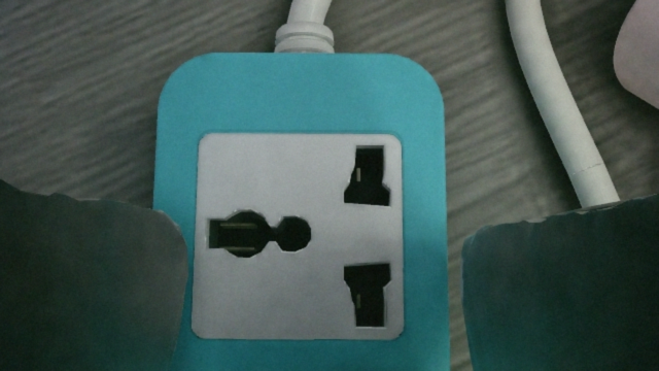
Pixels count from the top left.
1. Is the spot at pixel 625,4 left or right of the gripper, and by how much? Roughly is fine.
0.07m to the right
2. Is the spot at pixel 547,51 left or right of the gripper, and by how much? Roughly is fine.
0.05m to the right
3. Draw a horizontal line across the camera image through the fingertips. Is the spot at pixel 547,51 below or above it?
above
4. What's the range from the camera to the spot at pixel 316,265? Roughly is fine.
approximately 0.11m
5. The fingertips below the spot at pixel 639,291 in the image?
no
